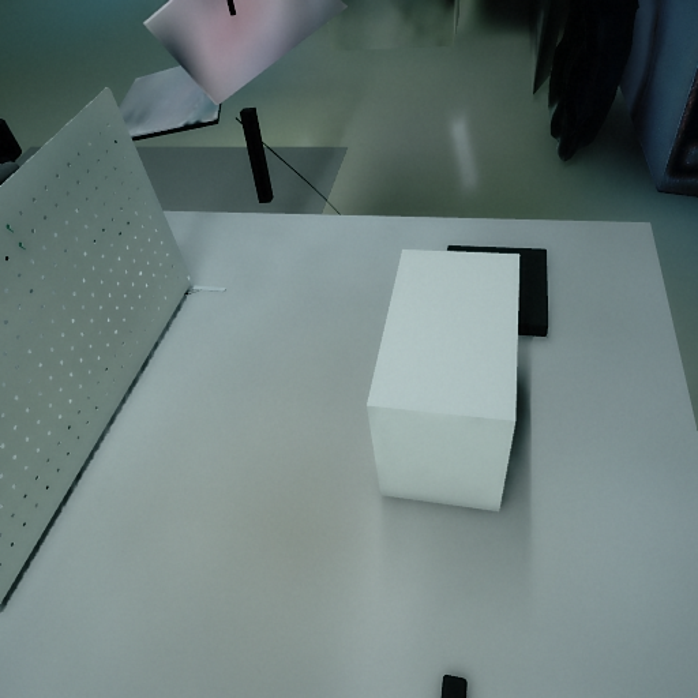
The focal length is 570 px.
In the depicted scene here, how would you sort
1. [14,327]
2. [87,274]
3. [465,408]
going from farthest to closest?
[87,274], [14,327], [465,408]

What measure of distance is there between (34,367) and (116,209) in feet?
0.864

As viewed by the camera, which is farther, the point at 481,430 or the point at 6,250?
the point at 6,250

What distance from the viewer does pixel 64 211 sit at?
0.733m

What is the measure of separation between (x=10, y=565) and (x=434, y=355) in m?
0.579

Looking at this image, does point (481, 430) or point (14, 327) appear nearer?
point (481, 430)

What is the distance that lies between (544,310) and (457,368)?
0.343 m

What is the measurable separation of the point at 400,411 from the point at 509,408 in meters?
0.110

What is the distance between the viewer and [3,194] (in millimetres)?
640

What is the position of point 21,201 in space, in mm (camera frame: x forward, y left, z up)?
(665, 384, 173)

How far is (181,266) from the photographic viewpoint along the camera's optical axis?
40.10 inches

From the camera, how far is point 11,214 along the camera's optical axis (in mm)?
653

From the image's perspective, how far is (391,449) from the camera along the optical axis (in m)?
0.649

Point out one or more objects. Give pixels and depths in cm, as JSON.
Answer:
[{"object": "white pegboard", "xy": [33, 172], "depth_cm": 67.8}]

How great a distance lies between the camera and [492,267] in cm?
71.0

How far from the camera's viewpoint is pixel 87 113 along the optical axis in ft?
2.481

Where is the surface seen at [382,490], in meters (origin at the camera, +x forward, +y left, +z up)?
(0.730, -0.043, -0.182)

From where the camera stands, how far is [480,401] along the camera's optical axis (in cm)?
58.0
